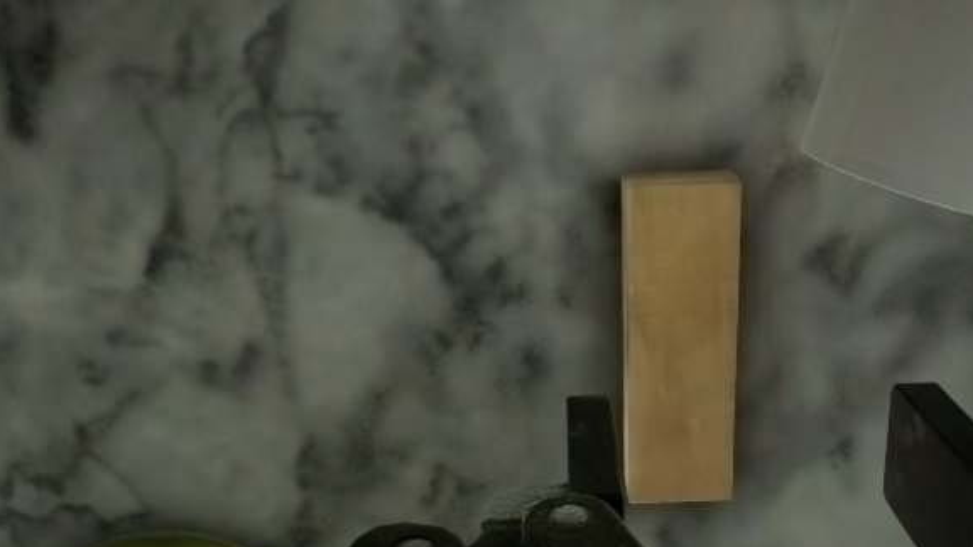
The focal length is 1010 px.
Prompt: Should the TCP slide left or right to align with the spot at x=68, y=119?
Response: Left

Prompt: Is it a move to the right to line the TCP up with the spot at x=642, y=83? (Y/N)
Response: N

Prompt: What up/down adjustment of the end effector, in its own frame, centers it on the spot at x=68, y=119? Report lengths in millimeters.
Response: Up 43 mm

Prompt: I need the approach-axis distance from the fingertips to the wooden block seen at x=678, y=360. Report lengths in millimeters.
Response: 57 mm

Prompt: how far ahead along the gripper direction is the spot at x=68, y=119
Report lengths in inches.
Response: 2.9 in

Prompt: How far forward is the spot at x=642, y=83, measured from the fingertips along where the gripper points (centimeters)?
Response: 7.4 cm

